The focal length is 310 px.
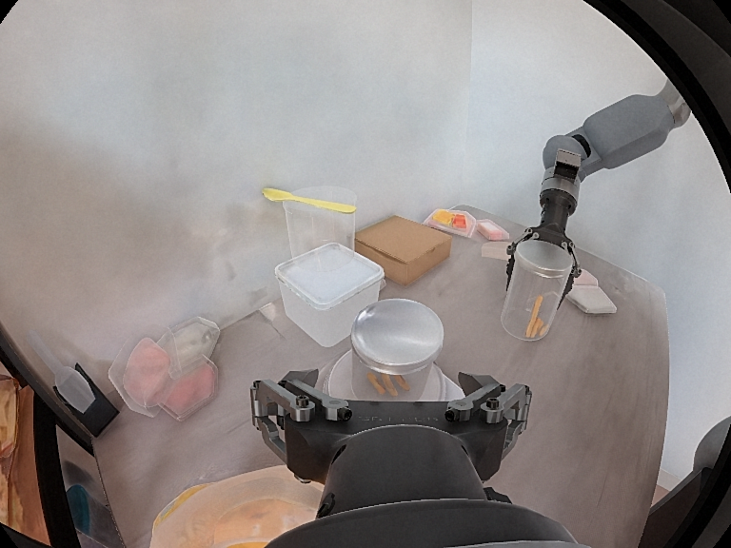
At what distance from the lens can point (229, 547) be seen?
139 millimetres

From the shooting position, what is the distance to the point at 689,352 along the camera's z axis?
20.06 inches

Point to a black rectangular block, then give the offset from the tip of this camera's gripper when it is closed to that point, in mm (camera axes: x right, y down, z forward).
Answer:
(95, 420), offset (-396, 130, 48)

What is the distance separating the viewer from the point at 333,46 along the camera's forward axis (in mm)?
416

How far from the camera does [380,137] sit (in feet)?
1.935

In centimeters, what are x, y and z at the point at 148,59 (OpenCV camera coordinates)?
(-26.7, -26.3, 24.0)

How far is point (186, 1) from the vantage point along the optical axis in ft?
0.750

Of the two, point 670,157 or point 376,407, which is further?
point 670,157

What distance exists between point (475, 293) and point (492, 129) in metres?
0.526

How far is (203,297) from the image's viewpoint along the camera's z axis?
0.448 metres

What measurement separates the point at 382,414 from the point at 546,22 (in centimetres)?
91.8

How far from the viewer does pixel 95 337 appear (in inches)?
12.61

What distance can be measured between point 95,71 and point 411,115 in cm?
61.5

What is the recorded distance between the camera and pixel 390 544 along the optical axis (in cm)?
2.8

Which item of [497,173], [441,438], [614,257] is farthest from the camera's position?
[497,173]

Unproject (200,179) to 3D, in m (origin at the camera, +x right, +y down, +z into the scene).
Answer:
(-0.232, -0.133, 0.371)

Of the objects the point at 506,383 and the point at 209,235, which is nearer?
the point at 506,383

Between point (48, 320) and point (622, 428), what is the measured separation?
822 mm
